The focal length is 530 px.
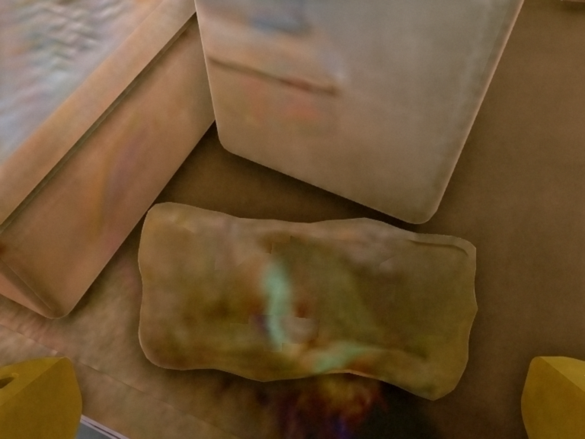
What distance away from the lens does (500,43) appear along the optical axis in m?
0.081

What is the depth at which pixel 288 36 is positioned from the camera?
95 millimetres

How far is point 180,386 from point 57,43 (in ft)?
0.232

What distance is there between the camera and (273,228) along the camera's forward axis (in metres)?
0.100

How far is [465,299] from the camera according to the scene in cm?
9.9

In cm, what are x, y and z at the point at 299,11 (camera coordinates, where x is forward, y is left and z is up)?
(9.0, -0.1, 3.5)

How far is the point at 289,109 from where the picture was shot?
11.1 cm

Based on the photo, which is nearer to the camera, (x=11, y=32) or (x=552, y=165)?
(x=11, y=32)

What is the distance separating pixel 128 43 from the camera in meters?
0.100

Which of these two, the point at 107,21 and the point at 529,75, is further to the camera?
the point at 529,75

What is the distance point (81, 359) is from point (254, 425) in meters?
0.040

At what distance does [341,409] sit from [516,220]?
0.062m

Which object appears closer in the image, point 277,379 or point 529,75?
point 277,379

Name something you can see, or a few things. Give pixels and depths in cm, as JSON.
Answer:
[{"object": "small tea pouch", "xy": [384, 277], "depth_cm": 9.8}]

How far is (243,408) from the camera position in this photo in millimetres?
106

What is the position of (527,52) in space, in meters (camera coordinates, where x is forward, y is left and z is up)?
(0.159, -0.071, 0.050)

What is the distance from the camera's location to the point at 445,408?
105 millimetres
